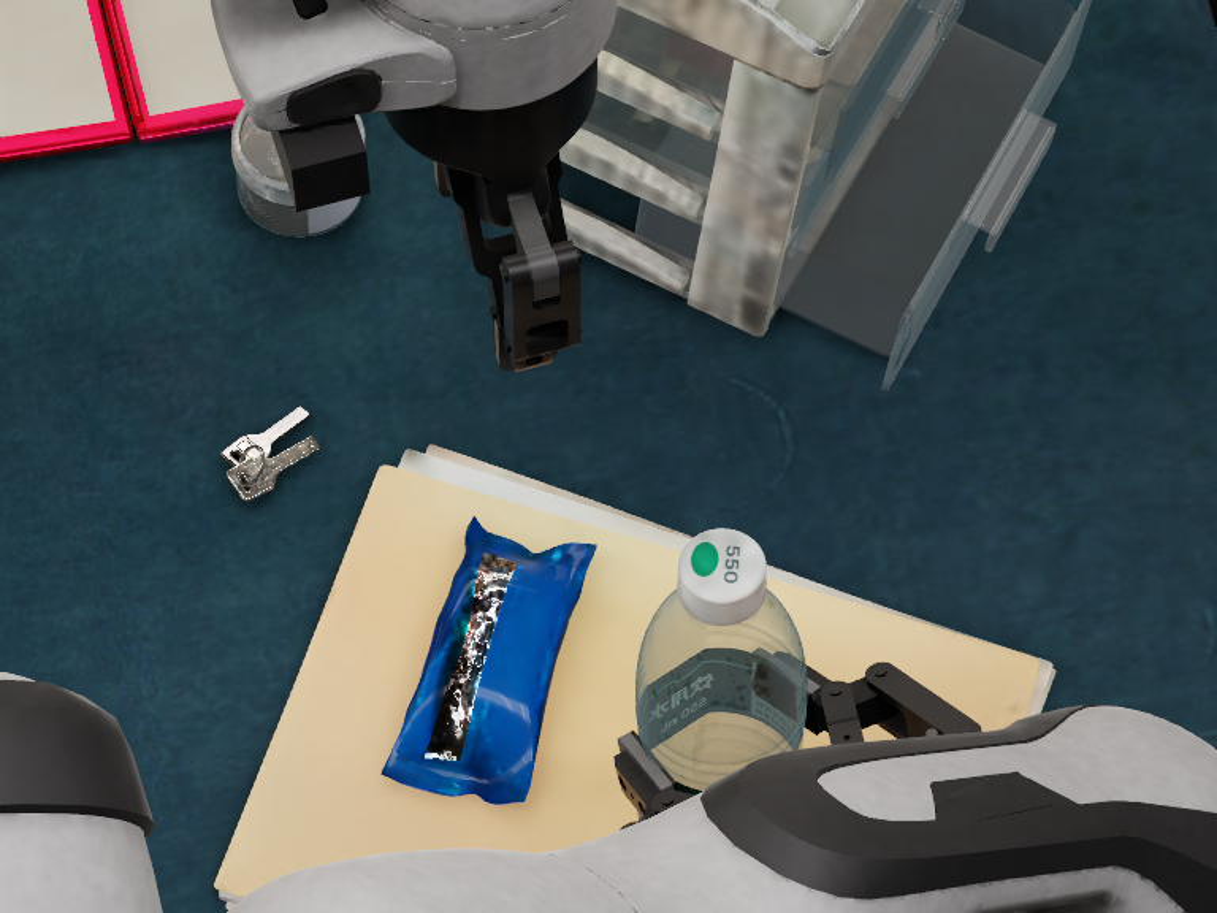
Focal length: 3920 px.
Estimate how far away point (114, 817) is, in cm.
100.4
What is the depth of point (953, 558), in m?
1.692
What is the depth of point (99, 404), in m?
1.709
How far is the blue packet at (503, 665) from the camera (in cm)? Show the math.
Actual size ≈ 5.3 cm
Edges: (429, 645), (553, 679)
Apparent size = √((553 − 429)² + (679 − 645)²) = 129 px
Distance = focal length × actual size / apparent size = 3920 × 5.3 / 129 = 161.1 cm
